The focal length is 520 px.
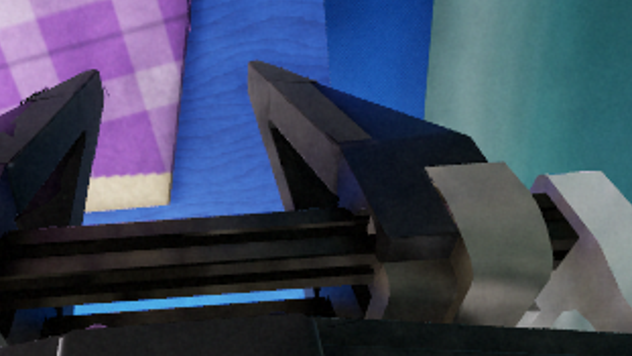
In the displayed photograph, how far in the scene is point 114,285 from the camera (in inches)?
3.41

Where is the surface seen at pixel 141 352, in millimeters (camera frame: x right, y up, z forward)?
(-18, -18, 52)

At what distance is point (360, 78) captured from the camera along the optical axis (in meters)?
0.295

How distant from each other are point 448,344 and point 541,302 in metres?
0.048

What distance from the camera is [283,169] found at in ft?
0.449

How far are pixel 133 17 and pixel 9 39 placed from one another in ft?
0.134

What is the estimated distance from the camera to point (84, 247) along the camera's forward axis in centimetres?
8.5

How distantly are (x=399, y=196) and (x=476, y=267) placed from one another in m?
0.014

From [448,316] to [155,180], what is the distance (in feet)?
0.394

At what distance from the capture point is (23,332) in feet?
0.293

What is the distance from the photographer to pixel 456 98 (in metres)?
0.305

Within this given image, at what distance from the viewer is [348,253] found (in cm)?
9.0

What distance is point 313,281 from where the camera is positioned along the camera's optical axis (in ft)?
0.309

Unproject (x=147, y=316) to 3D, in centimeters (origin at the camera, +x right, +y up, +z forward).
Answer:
(-3.6, -2.9, 10.8)

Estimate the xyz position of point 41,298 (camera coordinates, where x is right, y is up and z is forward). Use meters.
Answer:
(-0.046, -0.021, 0.082)

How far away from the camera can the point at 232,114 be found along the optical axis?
183mm
